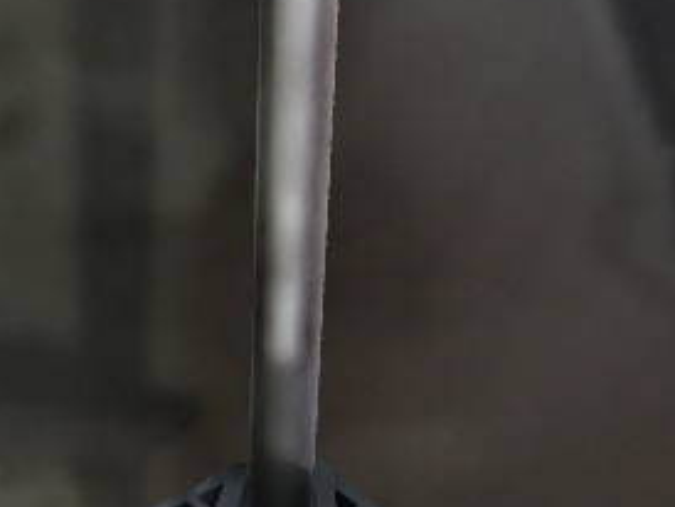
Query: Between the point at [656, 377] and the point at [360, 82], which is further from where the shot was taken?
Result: point at [656, 377]
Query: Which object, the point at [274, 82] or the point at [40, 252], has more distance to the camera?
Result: point at [40, 252]
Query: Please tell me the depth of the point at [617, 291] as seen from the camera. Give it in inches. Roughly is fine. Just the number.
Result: 5
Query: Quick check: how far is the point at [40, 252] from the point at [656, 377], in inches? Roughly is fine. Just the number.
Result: 3
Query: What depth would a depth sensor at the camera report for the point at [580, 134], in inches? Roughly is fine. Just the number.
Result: 5
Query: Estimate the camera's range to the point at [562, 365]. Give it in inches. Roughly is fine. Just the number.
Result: 5
